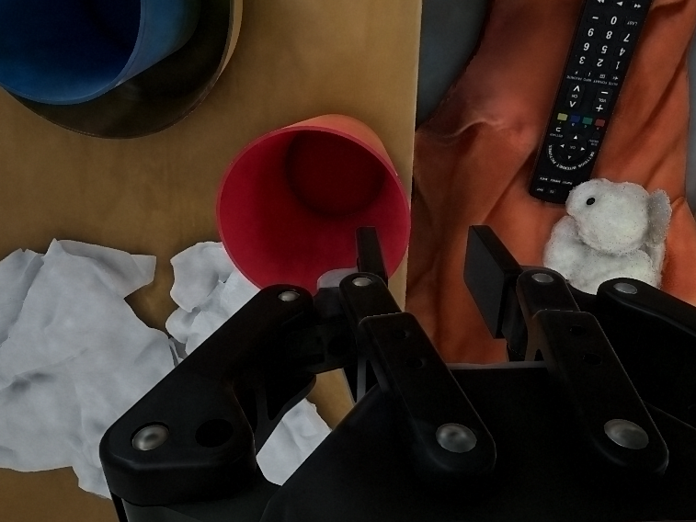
Of the spot at pixel column 72, row 480 and the spot at pixel column 583, row 363, the lower depth value goes to the spot at pixel column 583, row 363.
Of the spot at pixel column 20, row 321 and the spot at pixel column 625, row 324, the lower depth value goes to the spot at pixel column 625, row 324.
Of the spot at pixel column 320, row 322 and the spot at pixel column 437, row 241, the lower depth value goes to the spot at pixel column 320, row 322.
